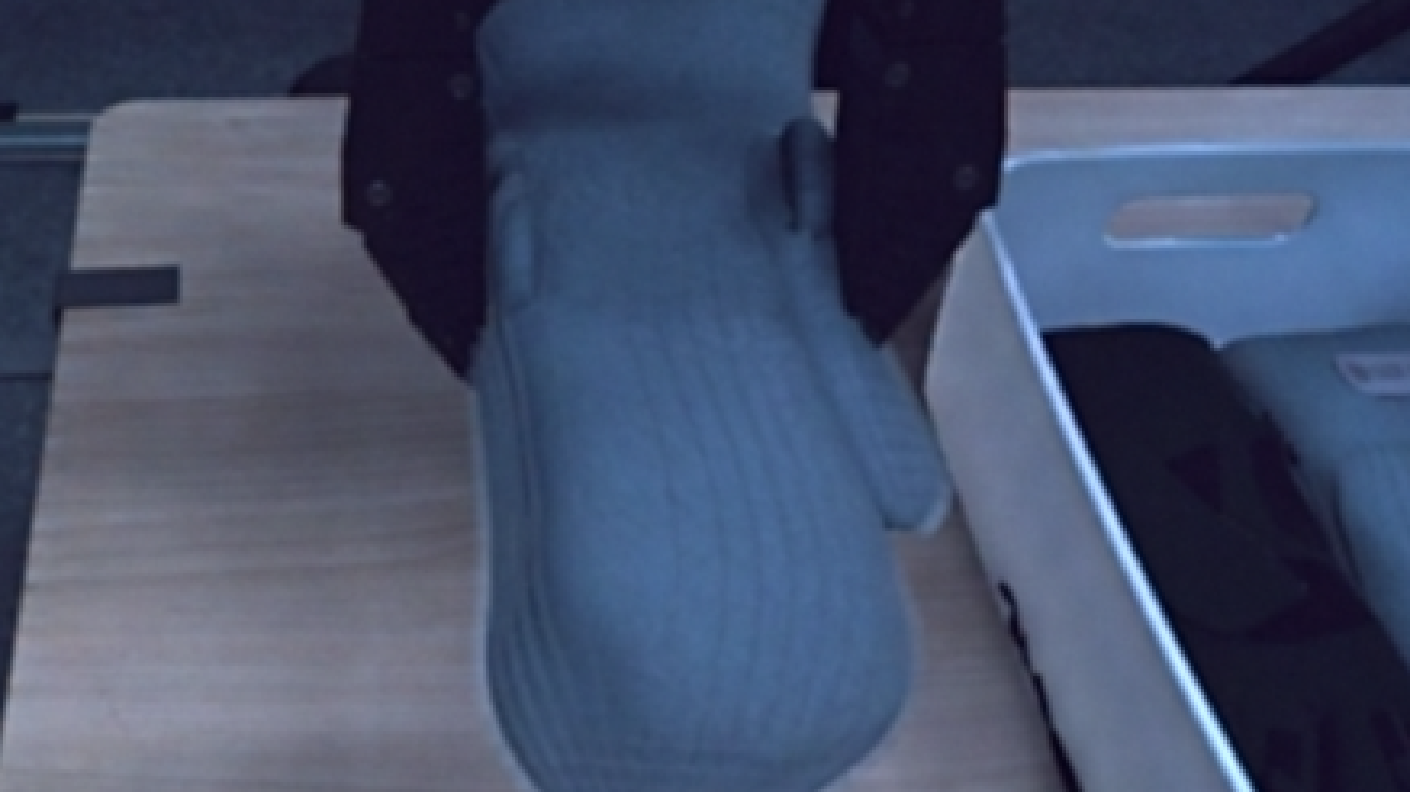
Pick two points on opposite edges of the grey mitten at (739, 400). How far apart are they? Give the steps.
True size: about 9.8 cm
Opposite edges: (467, 407), (920, 397)
Size in pixels = sqrt((920 - 467)^2 + (407 - 397)^2) = 453 px
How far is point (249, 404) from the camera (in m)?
0.487
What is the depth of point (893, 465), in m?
0.292
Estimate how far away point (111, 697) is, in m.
0.412
